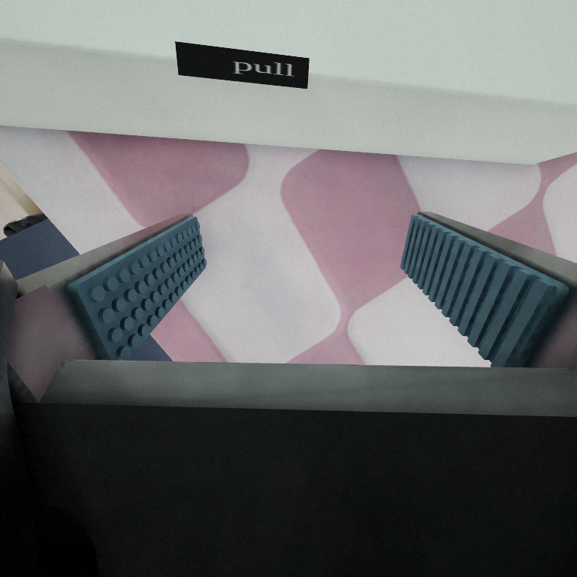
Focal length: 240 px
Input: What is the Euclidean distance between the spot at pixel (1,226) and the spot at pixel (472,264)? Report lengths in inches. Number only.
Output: 47.2
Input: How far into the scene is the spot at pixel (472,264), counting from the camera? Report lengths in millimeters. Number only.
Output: 60
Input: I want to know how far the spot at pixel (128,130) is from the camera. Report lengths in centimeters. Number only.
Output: 10.6
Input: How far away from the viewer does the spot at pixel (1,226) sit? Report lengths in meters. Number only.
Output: 0.766
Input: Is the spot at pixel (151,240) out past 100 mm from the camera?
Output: no
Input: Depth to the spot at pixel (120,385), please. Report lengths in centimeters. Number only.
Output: 2.3
